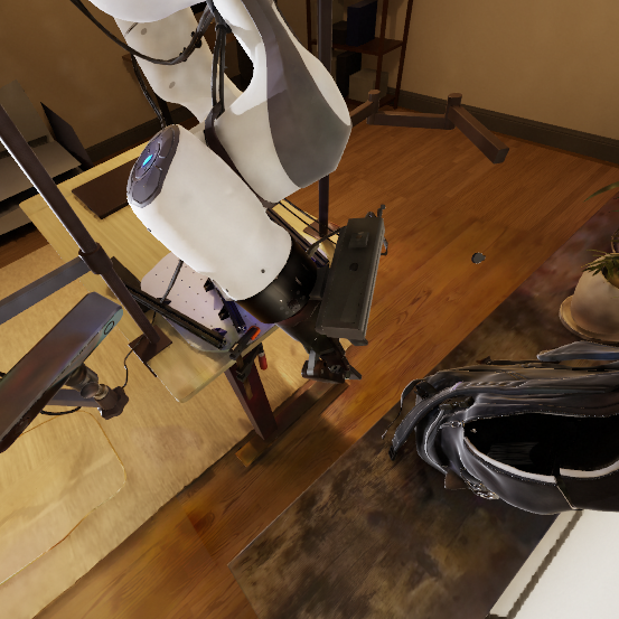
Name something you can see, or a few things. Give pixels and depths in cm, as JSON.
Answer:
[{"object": "beige plant pot", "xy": [592, 296], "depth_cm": 84.0}]

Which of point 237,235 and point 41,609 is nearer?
point 237,235

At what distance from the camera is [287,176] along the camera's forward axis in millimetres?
317

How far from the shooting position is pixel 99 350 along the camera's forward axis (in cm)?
186.4

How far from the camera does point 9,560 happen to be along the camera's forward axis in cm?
117.0

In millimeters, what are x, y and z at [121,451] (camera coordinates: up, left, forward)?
(-701, 926, 1465)

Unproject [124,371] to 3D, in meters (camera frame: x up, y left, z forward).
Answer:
(-0.361, 1.068, 1.765)

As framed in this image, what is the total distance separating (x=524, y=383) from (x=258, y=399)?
31.71 inches

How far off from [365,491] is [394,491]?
2.35 inches

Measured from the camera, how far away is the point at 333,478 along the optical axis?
0.70 metres

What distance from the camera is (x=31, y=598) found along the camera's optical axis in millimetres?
1090

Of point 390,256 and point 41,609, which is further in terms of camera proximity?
point 390,256

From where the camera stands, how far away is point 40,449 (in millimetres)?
1476

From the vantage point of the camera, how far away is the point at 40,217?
3.898 feet

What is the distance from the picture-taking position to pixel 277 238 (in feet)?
1.01

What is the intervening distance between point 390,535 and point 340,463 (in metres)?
0.16

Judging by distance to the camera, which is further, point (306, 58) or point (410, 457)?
point (410, 457)

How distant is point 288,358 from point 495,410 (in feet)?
4.54
